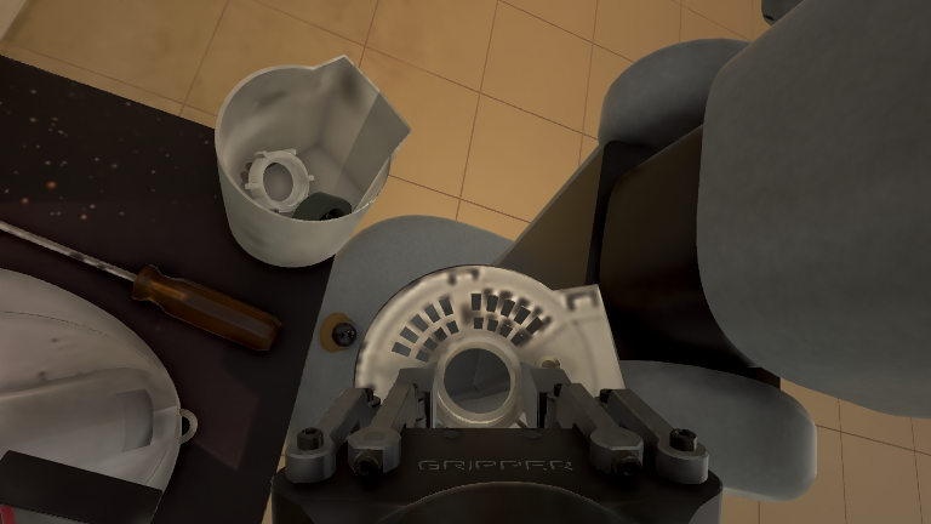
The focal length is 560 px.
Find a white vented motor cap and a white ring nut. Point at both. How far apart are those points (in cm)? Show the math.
White vented motor cap: at (589, 336), depth ≈ 24.2 cm
White ring nut: at (293, 165), depth ≈ 41.5 cm
Difference across the image ≈ 20.9 cm
Depth difference = 41.5 − 24.2 = 17.3 cm
Straight-line distance = √(difference across the image² + depth difference²) = √(20.9² + 17.3²) = 27.1 cm
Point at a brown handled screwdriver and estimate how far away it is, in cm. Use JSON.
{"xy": [182, 295], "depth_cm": 37.2}
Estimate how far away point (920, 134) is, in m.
0.166
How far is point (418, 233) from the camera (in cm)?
99.6
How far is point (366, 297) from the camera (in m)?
0.926
